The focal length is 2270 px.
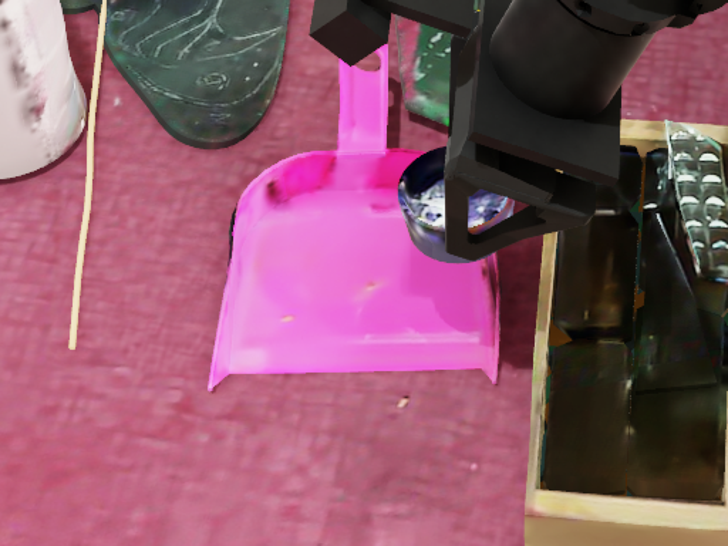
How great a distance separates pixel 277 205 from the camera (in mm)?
1144

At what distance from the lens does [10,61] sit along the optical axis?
3.634ft

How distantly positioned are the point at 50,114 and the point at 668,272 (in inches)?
12.78

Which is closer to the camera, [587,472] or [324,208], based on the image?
[587,472]

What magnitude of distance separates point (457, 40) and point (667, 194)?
15.8cm

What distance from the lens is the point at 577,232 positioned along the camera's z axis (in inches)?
42.61

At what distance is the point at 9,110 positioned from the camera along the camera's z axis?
3.708 ft

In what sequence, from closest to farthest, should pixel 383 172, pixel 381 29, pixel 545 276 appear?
pixel 381 29
pixel 545 276
pixel 383 172

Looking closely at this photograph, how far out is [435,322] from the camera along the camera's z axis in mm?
1091

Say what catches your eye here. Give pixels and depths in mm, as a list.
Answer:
- pink dustpan (310, 303): 1103 mm

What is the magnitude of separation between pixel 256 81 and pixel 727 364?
1.031ft

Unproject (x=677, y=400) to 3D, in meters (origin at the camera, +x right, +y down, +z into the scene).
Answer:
(0.140, 0.057, 1.017)

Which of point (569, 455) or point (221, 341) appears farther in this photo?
point (221, 341)

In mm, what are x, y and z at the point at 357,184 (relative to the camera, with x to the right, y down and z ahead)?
(-3, -45, 1144)

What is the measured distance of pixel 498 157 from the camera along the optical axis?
947mm

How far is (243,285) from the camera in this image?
111.3 cm

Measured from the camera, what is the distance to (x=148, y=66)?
1.212 metres

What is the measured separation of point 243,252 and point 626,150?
0.640 feet
